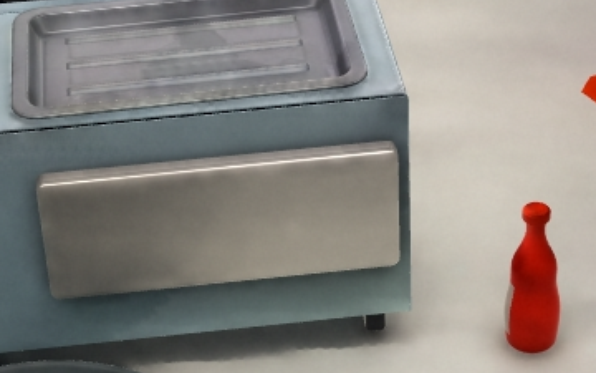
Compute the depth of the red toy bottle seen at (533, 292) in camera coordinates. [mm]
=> around 1225 millimeters
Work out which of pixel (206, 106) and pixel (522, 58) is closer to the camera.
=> pixel (206, 106)
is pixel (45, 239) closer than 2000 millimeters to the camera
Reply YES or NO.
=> YES
